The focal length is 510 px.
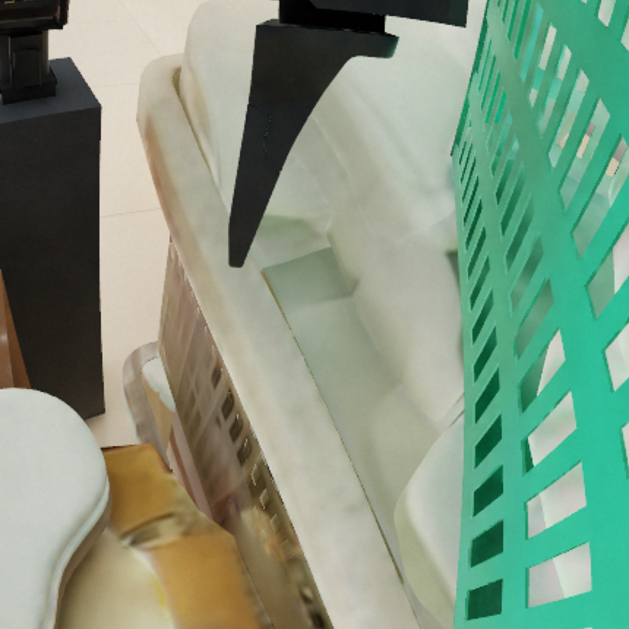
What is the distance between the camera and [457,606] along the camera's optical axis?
0.116m

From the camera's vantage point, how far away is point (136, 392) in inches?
22.76

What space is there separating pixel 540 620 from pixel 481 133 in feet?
0.515

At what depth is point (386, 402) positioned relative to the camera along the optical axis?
25.4 centimetres

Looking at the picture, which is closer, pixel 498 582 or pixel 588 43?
pixel 588 43

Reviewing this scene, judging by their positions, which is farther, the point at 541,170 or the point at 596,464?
the point at 541,170

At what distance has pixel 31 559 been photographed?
0.170 meters

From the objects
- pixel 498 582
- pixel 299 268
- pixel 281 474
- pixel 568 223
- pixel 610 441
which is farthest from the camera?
pixel 299 268

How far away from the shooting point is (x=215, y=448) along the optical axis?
41.8 centimetres

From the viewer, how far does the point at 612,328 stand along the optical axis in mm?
70

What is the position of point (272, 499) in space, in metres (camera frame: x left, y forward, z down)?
(0.025, 0.316, 0.121)

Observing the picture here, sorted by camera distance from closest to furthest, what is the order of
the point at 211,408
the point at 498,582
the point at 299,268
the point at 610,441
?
the point at 610,441 < the point at 498,582 < the point at 299,268 < the point at 211,408

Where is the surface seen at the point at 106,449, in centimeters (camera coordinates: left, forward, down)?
(10.8, 24.5, 7.3)

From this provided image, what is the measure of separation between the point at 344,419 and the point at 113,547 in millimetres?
130

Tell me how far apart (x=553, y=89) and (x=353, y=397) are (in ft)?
0.625

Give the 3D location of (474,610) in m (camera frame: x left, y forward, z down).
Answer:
(-0.045, 0.115, 0.078)

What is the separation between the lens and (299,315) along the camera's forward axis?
0.877ft

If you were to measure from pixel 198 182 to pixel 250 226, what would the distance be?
0.143m

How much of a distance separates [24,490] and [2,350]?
0.683 ft

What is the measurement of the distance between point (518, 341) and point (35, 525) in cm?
20.8

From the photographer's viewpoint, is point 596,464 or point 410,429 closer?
point 596,464

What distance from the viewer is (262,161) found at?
11.9 cm

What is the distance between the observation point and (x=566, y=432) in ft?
0.342
